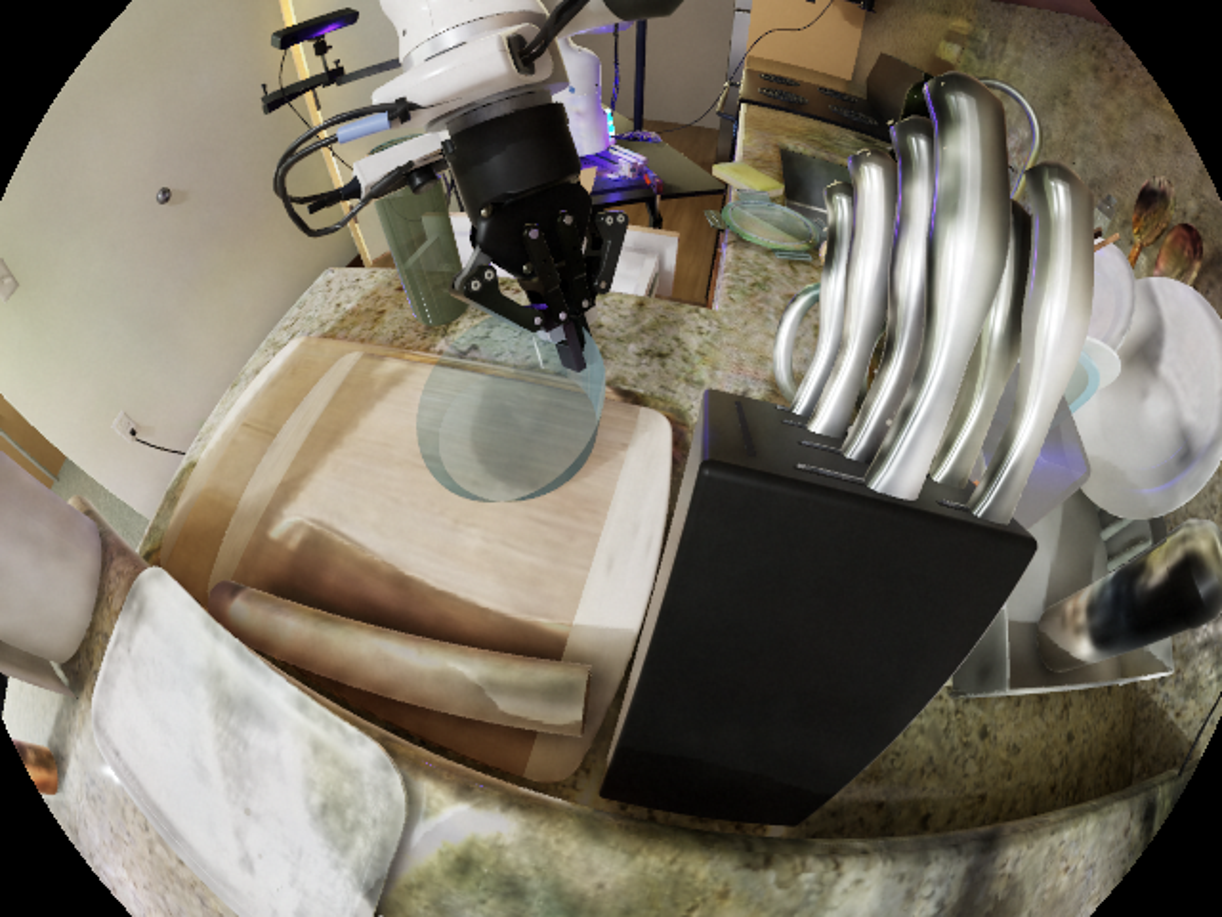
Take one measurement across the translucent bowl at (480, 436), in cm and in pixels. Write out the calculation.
Physical span ≈ 13.4 cm
Edge pixels: (420, 402), (599, 422)
Apparent span = sqrt((599 - 420)^2 + (422 - 402)^2) = 180 px
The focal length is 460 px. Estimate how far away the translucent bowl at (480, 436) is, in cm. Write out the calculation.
Distance from the camera = focal length * physical span / apparent span = 460 * 13.4 / 180 = 34.2 cm
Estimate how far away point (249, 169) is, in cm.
108.3
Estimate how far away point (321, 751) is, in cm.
15.6
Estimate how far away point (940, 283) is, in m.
0.10
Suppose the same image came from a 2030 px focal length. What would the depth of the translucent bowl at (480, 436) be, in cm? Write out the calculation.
Distance from the camera = focal length * physical span / apparent span = 2030 * 13.4 / 180 = 151.1 cm
